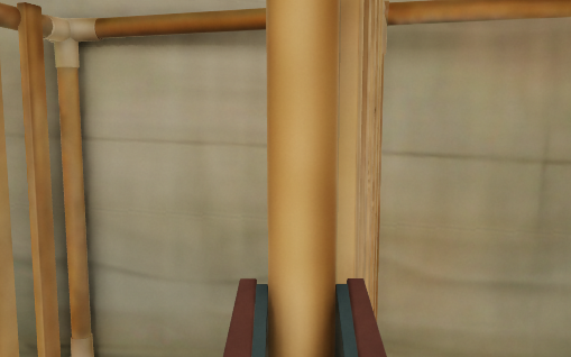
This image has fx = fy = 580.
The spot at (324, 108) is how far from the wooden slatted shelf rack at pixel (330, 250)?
roughly 3.5cm

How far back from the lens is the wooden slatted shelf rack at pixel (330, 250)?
roughly 14.1cm

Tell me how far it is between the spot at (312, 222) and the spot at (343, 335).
roughly 2.7cm

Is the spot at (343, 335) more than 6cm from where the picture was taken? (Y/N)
Y

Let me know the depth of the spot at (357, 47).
roughly 18.5cm

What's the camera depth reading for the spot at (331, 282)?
roughly 14.3cm

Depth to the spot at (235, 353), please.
roughly 12.5cm

